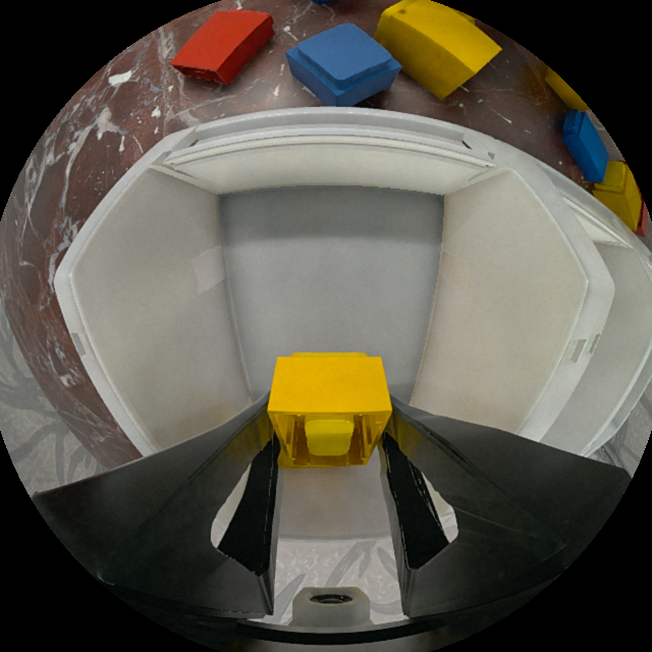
what depth is the blue toy brick seen at (354, 69) at
46mm.
Looking at this photo, what's the depth of the red toy brick seen at (227, 79)?
57mm.
How far does the point at (422, 233) lie from the point of view of this shot?
94mm.
How far away does the point at (168, 171) sit from the point where this was shot?
49mm.
Any idea how far the yellow toy brick seen at (312, 413) is from the blue toy brick seen at (354, 69)?
112mm.
Does the camera see the yellow toy brick seen at (312, 413) at a greater distance than the point at (366, 224)? Yes or no?
No.
checking depth order, the point at (520, 358) or the point at (284, 362) nearer the camera?
The point at (520, 358).
how much behind the point at (120, 396) is the point at (283, 166)
23mm.
